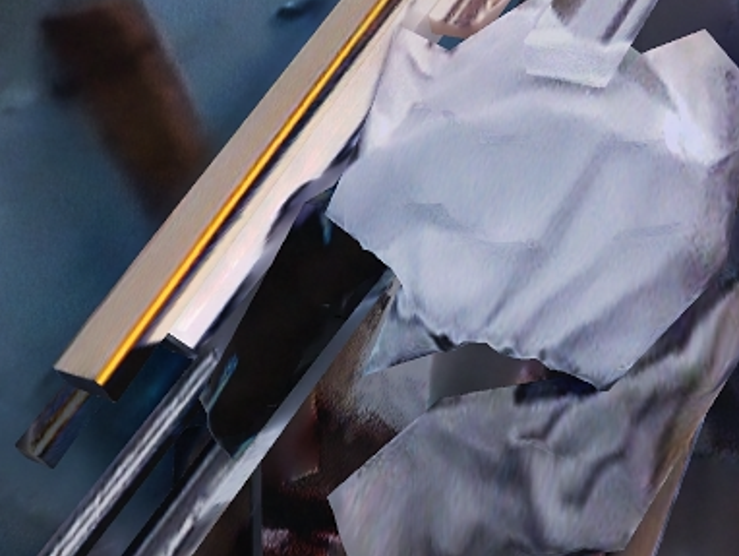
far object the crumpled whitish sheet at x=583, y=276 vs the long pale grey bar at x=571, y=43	The long pale grey bar
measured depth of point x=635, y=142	61.3 centimeters
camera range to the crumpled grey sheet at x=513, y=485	50.4 centimeters
